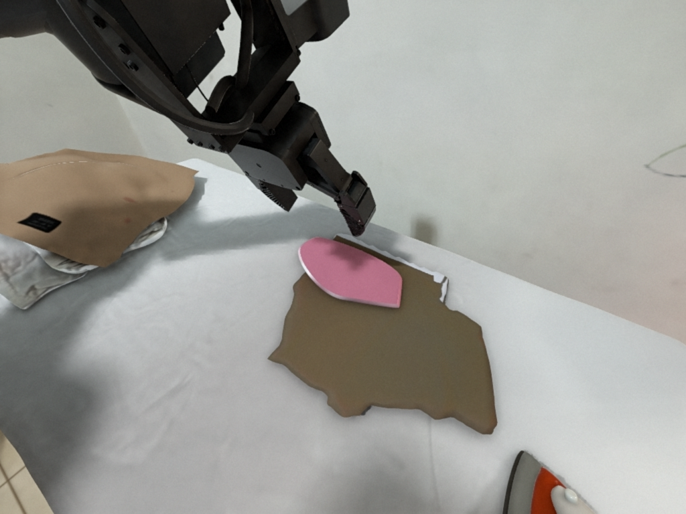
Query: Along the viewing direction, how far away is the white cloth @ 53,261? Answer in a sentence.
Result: It's roughly 332 mm from the lens.
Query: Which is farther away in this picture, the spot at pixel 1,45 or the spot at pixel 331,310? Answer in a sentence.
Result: The spot at pixel 1,45 is farther.
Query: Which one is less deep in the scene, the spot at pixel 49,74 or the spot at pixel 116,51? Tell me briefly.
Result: Going with the spot at pixel 116,51.
